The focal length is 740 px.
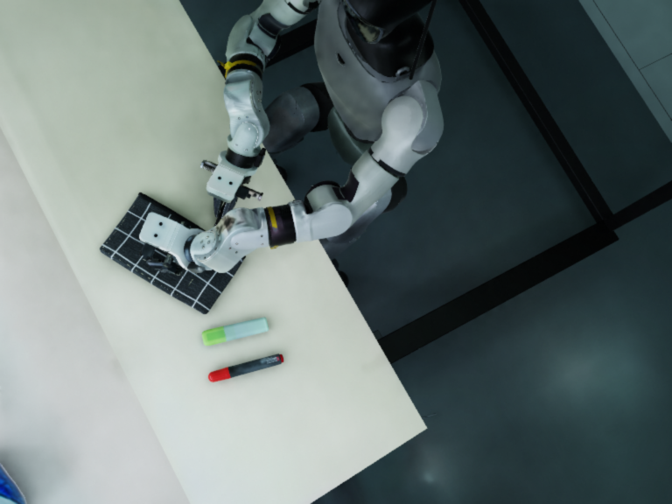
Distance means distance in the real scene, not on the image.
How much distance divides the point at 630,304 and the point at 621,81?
29.12 inches

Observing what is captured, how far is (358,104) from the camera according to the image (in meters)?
1.146

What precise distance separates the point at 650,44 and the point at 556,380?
1.187m

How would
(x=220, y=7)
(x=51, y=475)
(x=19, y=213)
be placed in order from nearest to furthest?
(x=51, y=475) → (x=19, y=213) → (x=220, y=7)

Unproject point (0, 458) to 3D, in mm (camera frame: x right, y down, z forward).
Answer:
(-528, 326, 1163)

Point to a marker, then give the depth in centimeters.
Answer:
[263,361], 123.7 centimeters

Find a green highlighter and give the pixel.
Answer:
(238, 329)

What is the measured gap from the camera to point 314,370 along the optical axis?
1.264 m

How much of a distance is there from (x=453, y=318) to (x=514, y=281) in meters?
0.211

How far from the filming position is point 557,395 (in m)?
2.122

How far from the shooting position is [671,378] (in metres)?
2.183

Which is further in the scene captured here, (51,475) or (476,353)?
(476,353)

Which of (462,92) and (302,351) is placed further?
(462,92)

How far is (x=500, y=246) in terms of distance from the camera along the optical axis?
7.251 feet

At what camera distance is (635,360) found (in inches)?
85.85

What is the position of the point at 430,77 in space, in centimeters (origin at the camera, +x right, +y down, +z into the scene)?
(14.0, -25.7, 108.8)

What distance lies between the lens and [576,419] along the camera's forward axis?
83.18 inches

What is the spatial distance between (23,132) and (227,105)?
39.9 centimetres

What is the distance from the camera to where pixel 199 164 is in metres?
1.325
